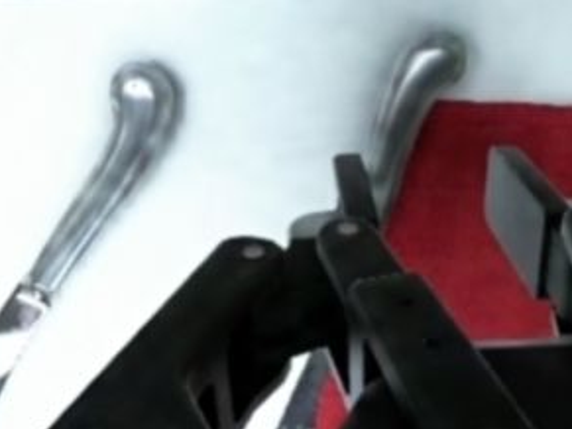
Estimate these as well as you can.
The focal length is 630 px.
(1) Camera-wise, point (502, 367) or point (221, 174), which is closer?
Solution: point (502, 367)
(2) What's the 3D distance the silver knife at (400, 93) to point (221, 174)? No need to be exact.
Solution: ~0.08 m
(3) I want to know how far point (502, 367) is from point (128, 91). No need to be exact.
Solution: ~0.18 m
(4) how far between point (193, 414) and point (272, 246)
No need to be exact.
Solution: ~0.04 m
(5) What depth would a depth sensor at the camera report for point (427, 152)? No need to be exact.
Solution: ~0.26 m
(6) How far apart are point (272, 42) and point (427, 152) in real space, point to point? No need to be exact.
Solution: ~0.08 m
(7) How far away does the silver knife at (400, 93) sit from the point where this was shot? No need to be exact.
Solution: ~0.23 m
